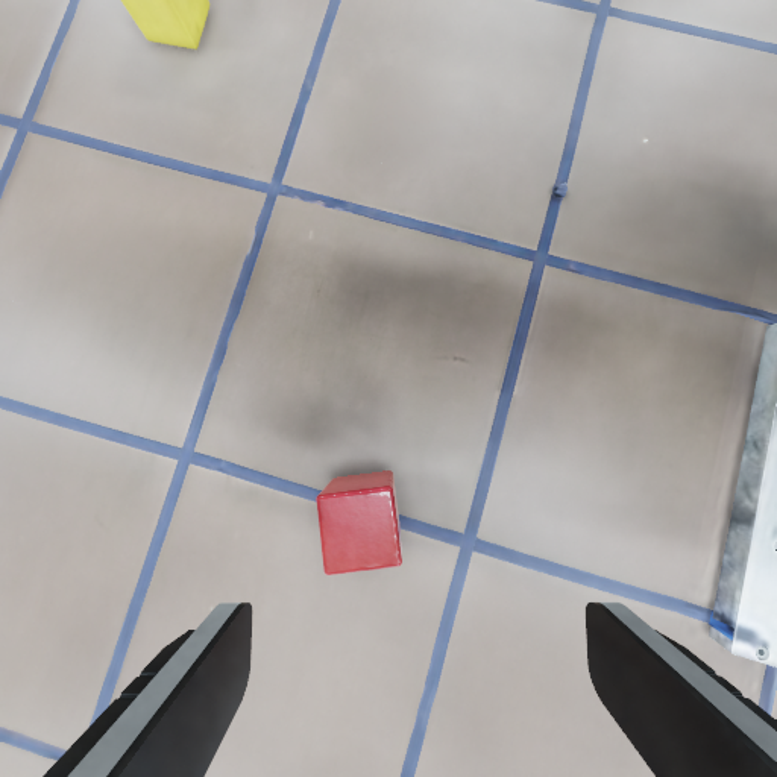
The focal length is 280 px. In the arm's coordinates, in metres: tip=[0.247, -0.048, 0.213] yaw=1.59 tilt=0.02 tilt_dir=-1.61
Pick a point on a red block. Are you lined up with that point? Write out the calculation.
Red block: at (346, 501)
Going straight down, the gripper lands at: (401, 481)
Offset right in the picture ≈ -0.036 m
Offset up in the picture ≈ 0.001 m
Picture right, in the arm's axes = (cos(yaw), sin(yaw)) = (cos(1.59), sin(1.59)) = (-0.019, 1.000)
Picture up, in the arm's axes = (-sin(yaw), cos(yaw)) = (-1.000, -0.019)
Move = offset right × picture right + offset up × picture up = -0.036 × (-0.019, 1.000) + 0.001 × (-1.000, -0.019) = (0.000, -0.036) m
Goal = tip + move = (0.247, -0.048) + (0.000, -0.036) = (0.247, -0.084) m
Length of the move = √(0.000² + (-0.036)²) = 0.036 m
Lined up (within 0.02 m)? 0.036 ≥ 0.02, so no
